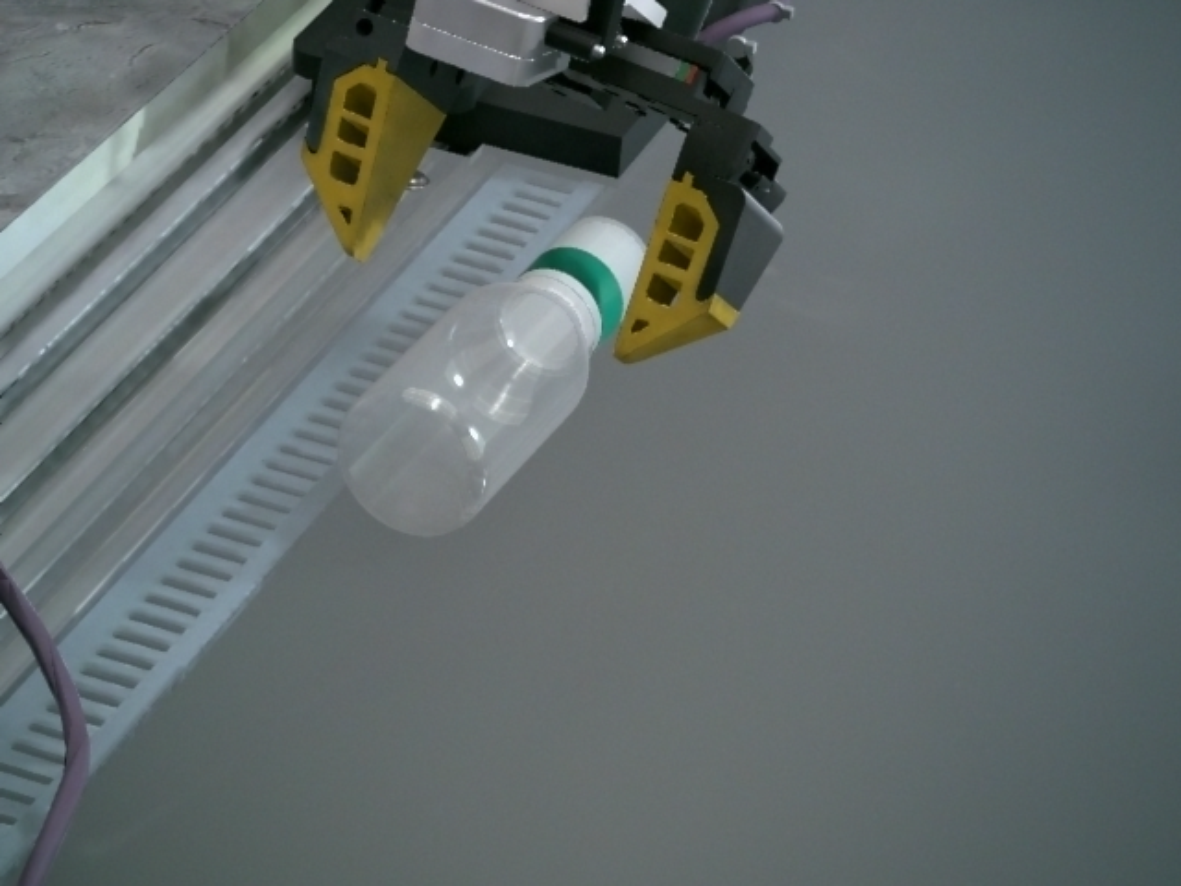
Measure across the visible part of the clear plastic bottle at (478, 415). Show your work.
Real size ≈ 5.0 cm
Endpoints: (410, 347), (524, 461)
Size in the image = √((524 - 410)² + (461 - 347)²) = 161 px
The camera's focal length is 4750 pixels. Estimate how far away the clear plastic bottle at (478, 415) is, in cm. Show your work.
Depth = focal length · real size / size in the image = 4750 · 5.0 / 161 = 147.5 cm
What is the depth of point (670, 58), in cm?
148.3
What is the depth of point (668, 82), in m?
1.482
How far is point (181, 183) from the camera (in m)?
1.716
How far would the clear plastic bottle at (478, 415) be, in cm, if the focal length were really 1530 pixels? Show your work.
Depth = focal length · real size / size in the image = 1530 · 5.0 / 161 = 47.5 cm
